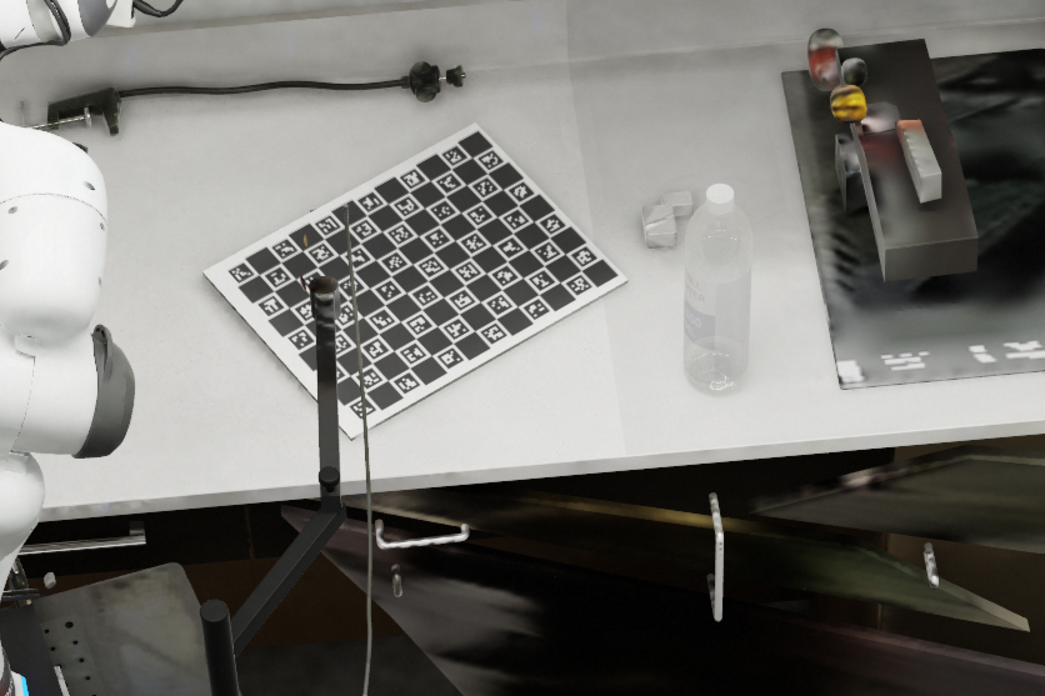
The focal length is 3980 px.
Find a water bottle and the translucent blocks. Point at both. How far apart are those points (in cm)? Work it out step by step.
Water bottle: pixel (711, 335), depth: about 432.0 cm
Translucent blocks: pixel (660, 219), depth: about 454.4 cm
Difference across the image: about 14.7 cm
Depth difference = 454.4 - 432.0 = 22.4 cm
Distance = sqrt(difference across the image^2 + depth difference^2) = sqrt(14.7^2 + 22.4^2) = 26.8 cm
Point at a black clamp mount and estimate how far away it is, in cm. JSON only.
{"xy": [105, 108], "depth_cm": 470.0}
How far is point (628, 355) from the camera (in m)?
4.448
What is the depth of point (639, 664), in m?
4.658
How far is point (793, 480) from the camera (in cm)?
444.5
